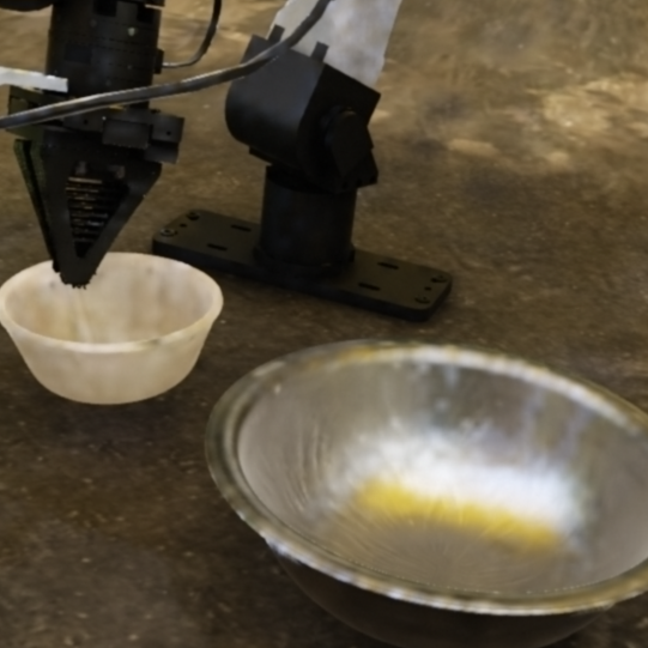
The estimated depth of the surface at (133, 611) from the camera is 62.0 cm.
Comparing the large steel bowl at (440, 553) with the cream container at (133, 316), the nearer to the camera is the large steel bowl.
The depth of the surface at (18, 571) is 63.8 cm.
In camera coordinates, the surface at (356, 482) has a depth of 70.1 cm.
